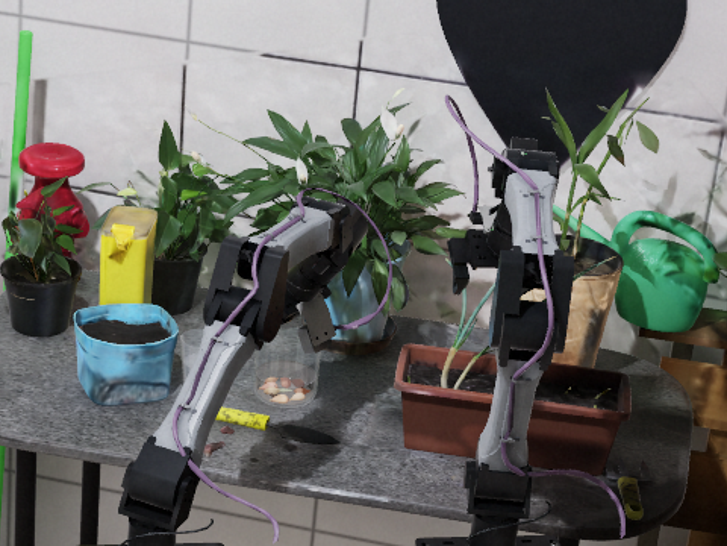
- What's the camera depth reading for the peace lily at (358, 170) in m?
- 2.96 meters.
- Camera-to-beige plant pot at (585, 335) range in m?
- 2.96 meters.
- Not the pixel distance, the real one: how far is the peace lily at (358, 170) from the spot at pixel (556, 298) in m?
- 0.81 meters.
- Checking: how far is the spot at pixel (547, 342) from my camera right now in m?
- 2.20 meters.
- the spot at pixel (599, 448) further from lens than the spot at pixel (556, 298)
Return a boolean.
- True
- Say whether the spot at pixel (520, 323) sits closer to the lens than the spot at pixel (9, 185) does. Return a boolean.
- True
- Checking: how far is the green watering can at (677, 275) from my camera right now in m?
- 3.05 meters.
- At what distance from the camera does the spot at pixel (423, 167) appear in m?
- 3.00 meters.
